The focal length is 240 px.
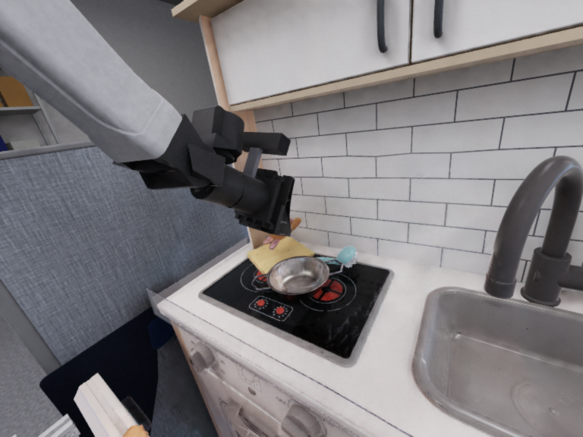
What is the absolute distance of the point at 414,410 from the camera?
21.9 centimetres

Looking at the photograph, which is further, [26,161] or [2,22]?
[26,161]

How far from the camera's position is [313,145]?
441 mm

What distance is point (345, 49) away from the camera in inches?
11.71

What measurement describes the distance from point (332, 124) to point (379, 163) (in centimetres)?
10.1

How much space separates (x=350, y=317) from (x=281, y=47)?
1.253 ft

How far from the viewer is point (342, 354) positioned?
0.275m

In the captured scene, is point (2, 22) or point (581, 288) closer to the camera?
point (2, 22)

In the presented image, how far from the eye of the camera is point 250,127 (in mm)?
485

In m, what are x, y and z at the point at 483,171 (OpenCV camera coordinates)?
(0.251, -0.061, 0.319)

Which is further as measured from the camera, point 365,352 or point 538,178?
point 365,352

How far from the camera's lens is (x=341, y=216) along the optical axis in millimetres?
465

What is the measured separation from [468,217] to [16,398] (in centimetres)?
170.3

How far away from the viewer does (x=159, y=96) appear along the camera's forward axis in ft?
0.720

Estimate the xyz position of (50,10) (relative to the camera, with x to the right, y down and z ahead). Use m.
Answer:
(-0.149, -0.129, 0.151)

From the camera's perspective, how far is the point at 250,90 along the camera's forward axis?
39.7 cm

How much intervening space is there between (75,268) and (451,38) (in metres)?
0.577
